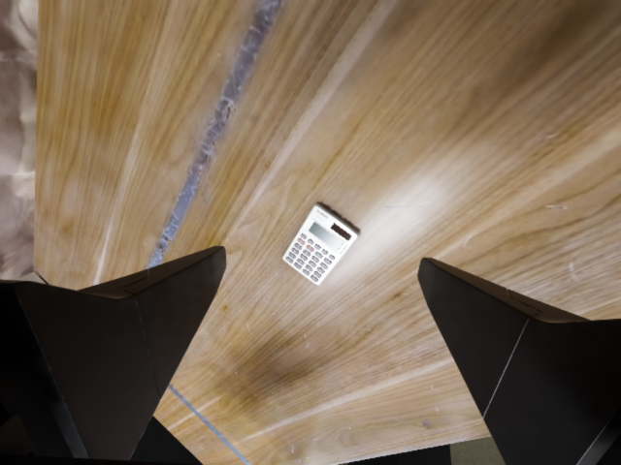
Query: hand lined up w/ the calculator near (305, 251) to within 3 centimetres?
Result: no
Query: gripper to the spot at (596, 305): go left or go right?
Result: Right, that's it.
Query: Is the spot at (578, 196) right of the gripper or left of it?
Result: Easy: right.
Query: Report the distance the spot at (578, 196) lies ahead of the fingertips along the gripper's heading.
Result: That'd be 8.5 centimetres.
Query: Would the gripper still be short of the calculator near (305, 251) after advancing 10 centimetres in the direction it points?
Result: yes
Query: State the up/down offset of the spot at (343, 354) from the gripper's pointing line in the end effector's frame.
Result: A correction of 21.9 centimetres down.
Query: What distance along the pointing axis separates the jaws from the spot at (596, 305)?
Result: The spot at (596, 305) is 7.4 centimetres ahead.
